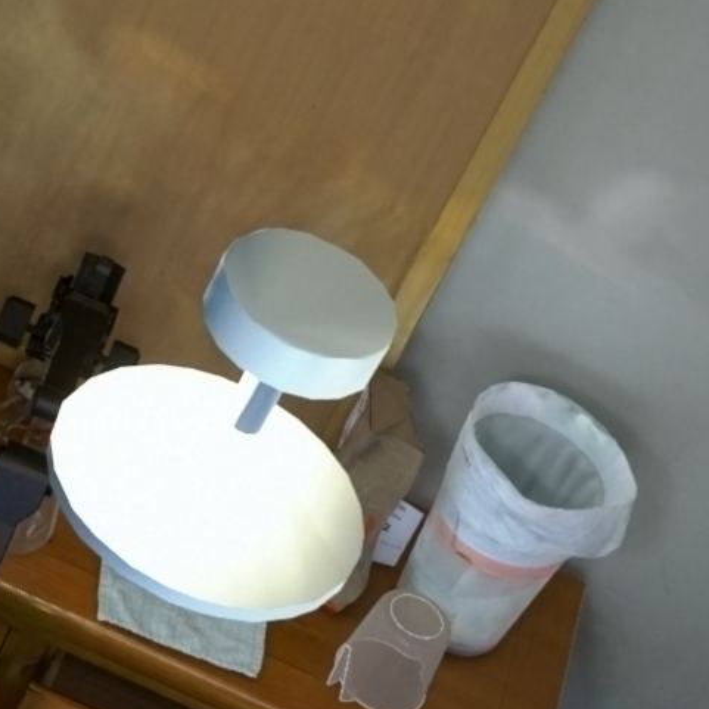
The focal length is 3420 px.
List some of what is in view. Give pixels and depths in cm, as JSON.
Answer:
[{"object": "translucent plastic measuring jug", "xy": [382, 669], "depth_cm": 435.5}, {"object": "white bin", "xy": [512, 466], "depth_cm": 453.4}]

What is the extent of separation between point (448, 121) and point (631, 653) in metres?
0.961

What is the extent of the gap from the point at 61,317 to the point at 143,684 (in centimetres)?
53.4

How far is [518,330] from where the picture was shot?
14.987 feet

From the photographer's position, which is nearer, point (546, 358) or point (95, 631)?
point (95, 631)

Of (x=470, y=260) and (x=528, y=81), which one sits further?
(x=470, y=260)

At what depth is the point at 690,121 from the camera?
14.210 ft

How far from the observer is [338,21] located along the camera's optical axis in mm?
4231

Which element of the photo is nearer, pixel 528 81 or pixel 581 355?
pixel 528 81

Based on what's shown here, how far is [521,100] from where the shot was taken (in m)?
4.241

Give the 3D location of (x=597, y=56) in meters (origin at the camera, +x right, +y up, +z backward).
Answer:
(0.306, 0.375, -4.302)

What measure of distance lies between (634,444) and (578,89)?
560 mm

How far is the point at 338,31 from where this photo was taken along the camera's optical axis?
13.905 feet

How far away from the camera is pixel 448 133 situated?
168.75 inches

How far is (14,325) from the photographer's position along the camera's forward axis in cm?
435.5

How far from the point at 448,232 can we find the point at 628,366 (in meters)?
0.366

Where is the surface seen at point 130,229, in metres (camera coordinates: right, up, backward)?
(-0.291, 0.163, -4.444)

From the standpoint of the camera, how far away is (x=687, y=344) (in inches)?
178.30
